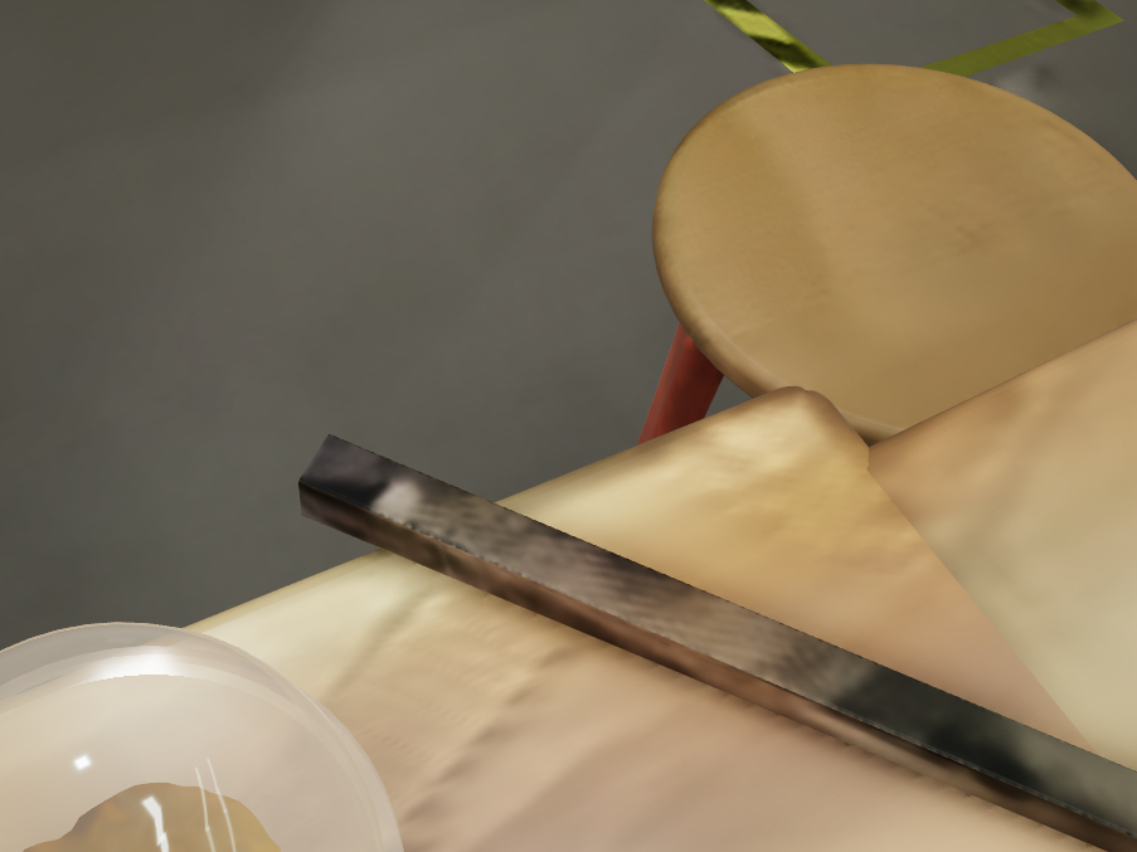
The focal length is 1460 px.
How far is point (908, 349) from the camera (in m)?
0.865
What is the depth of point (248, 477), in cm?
158.3
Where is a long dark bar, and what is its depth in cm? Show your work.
Pixel: (445, 536)
Endpoints: (711, 687), (744, 608)
Size in the image = sqrt((744 - 711)**2 + (687 - 608)**2) = 86 px
True size ~ 1.9 cm
Distance = focal length * true size / size in the image = 1460 * 1.9 / 86 = 32.3 cm
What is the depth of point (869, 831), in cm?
31.5
